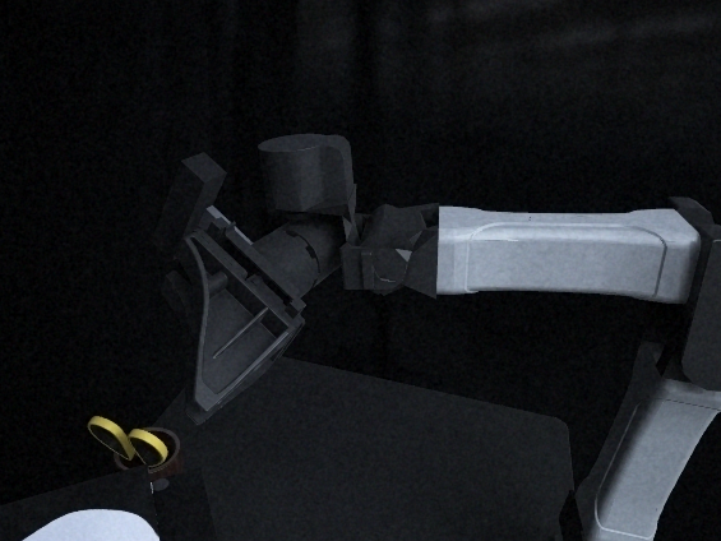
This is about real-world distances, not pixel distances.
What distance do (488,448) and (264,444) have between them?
328 mm

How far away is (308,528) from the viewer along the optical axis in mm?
714

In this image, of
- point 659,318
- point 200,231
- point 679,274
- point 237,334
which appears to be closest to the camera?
point 237,334

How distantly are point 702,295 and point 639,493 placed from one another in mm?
211

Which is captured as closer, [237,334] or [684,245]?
[237,334]

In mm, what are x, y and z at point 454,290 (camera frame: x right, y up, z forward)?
(72, -15, 456)

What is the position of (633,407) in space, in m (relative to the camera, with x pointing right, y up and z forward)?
(0.231, -0.117, 0.511)

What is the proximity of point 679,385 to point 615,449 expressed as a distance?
96 mm

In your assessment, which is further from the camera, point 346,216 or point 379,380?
point 379,380

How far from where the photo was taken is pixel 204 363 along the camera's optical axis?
358mm

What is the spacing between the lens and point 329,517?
73.2cm

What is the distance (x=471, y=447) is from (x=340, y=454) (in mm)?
196

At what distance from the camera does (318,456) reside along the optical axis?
2.704 feet

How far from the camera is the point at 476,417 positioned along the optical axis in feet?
3.045

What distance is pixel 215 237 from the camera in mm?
401

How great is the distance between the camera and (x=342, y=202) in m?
0.448

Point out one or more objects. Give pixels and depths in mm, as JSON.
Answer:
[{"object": "yellow scissors", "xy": [130, 448], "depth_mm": 642}]

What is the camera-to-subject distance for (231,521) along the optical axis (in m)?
0.713
